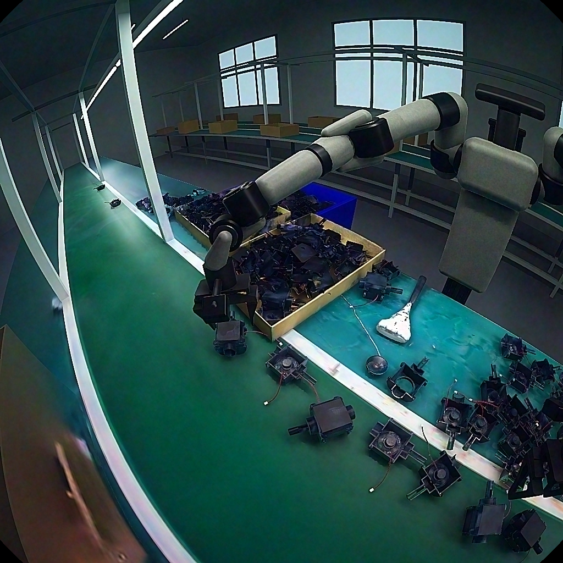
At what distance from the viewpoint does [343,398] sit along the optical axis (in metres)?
0.48

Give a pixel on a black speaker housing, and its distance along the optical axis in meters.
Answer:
(392,443), 0.371 meters

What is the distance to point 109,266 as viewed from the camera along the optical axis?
34.84 inches

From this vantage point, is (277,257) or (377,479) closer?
(377,479)

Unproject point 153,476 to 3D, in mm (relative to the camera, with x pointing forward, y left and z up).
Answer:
(354, 237, -361)

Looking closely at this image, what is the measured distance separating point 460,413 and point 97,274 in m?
1.21

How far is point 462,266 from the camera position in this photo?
625 mm

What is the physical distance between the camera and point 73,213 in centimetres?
147.5

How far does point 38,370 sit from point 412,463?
0.73 m

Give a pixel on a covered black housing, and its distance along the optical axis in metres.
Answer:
(489, 493), 0.242 metres

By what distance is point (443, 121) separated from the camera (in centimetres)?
42.8

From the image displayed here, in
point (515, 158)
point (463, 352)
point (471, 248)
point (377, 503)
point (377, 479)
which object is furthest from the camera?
point (471, 248)

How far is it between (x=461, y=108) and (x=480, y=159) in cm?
12.6

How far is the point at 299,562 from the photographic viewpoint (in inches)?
9.47

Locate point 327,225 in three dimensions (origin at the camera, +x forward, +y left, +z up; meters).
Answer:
(0.914, -0.165, 0.199)

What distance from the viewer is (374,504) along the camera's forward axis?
1.008ft

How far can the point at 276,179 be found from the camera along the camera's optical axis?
1.347 ft

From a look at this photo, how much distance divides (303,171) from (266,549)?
0.64 meters

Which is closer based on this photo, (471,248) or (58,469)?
(58,469)
